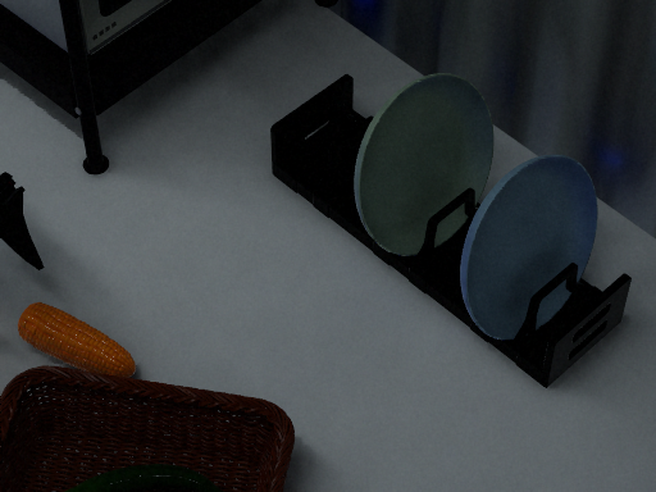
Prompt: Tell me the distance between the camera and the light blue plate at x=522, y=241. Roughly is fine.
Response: I'd estimate 1.6 m.

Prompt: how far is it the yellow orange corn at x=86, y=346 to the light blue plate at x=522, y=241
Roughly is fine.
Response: Estimated: 0.5 m.

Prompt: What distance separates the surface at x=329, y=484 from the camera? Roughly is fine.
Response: Looks like 1.5 m.

